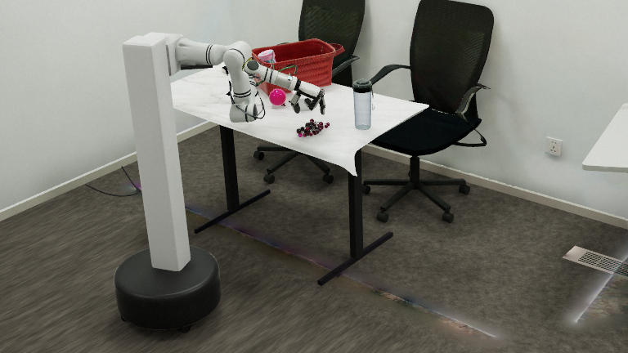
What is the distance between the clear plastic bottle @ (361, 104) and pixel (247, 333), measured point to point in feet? About 3.5 feet, straight-line.
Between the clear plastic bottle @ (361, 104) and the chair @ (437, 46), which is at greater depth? Probably the chair.
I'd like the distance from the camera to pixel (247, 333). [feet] 12.7 feet from the camera.
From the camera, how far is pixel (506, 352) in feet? It's about 12.1 feet away.
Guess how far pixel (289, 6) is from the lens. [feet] Pixel (289, 6) sits about 17.9 feet away.
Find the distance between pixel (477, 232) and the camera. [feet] Depth: 14.9 feet.
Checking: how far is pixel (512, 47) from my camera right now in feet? Approximately 15.0 feet.
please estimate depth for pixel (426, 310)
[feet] Estimated at 13.0 feet.
